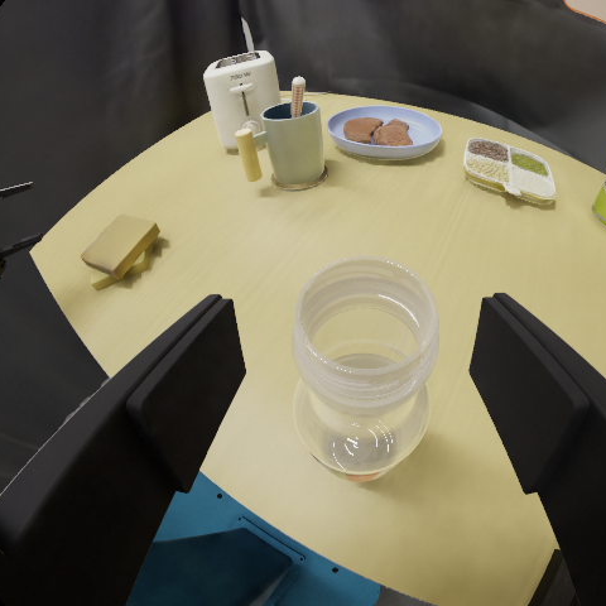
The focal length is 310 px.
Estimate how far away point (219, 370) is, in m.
0.064
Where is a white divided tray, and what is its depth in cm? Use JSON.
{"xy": [498, 168], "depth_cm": 42.1}
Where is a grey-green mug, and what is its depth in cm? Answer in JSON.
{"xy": [283, 145], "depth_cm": 37.4}
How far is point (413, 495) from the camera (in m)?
0.202
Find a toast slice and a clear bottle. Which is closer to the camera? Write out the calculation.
Toast slice: pixel (140, 264), depth: about 34.4 cm
Clear bottle: pixel (352, 304), depth: about 9.1 cm
Comparison: 9.1 < 34.4
Answer: clear bottle
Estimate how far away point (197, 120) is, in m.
0.687
